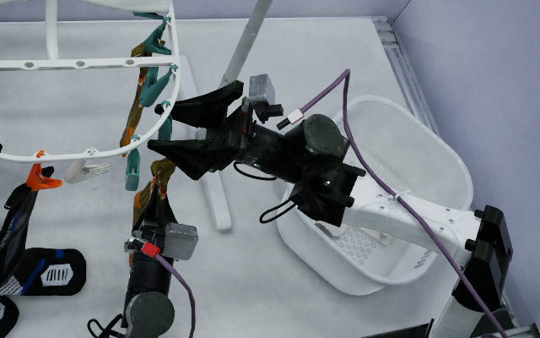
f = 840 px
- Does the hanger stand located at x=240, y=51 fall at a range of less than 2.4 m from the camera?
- Yes
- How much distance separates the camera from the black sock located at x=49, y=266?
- ~1.32 m
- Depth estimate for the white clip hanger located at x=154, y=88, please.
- ~1.12 m
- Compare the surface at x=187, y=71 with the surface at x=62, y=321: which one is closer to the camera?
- The surface at x=62, y=321
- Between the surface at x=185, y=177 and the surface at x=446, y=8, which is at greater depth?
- The surface at x=446, y=8
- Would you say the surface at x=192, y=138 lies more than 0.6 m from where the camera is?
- Yes
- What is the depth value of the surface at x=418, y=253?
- ~1.52 m
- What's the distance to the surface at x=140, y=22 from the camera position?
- ~1.66 m
